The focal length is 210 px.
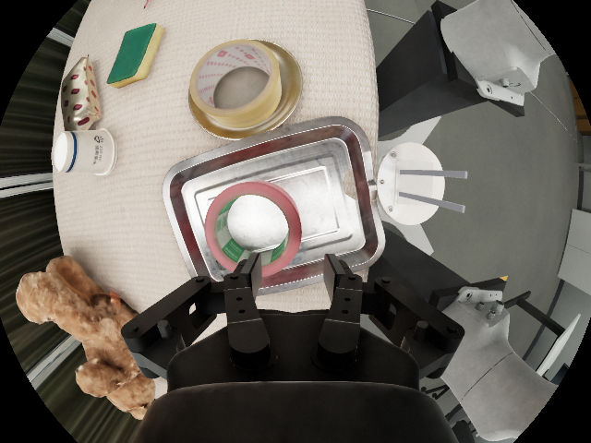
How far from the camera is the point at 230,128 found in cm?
22.7

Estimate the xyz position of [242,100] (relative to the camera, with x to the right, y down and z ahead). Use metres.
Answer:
(-0.063, -0.145, 0.221)

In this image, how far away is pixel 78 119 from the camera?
0.17 m

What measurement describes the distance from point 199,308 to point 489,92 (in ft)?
1.47

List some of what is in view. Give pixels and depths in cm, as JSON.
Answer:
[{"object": "white cup", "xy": [90, 149], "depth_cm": 17.7}, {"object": "snack package", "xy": [82, 109], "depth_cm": 17.4}, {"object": "red tape", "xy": [216, 216], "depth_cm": 20.7}, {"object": "yellow tape", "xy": [202, 77], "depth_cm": 17.5}]

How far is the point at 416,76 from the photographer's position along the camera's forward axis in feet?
0.94

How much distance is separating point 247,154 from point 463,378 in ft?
1.35

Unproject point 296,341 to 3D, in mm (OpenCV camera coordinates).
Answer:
(0, 41, 65)

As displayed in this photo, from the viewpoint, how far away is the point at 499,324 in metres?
0.20

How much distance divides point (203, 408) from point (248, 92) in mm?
272

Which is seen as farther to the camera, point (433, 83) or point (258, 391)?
point (433, 83)

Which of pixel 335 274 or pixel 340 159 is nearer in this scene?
pixel 335 274

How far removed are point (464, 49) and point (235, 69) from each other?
0.32 m

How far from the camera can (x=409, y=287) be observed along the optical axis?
346 millimetres

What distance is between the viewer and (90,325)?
0.613ft

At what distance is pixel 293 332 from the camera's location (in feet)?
0.23

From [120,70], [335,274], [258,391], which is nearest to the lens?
[258,391]

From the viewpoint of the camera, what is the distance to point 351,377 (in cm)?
4.9
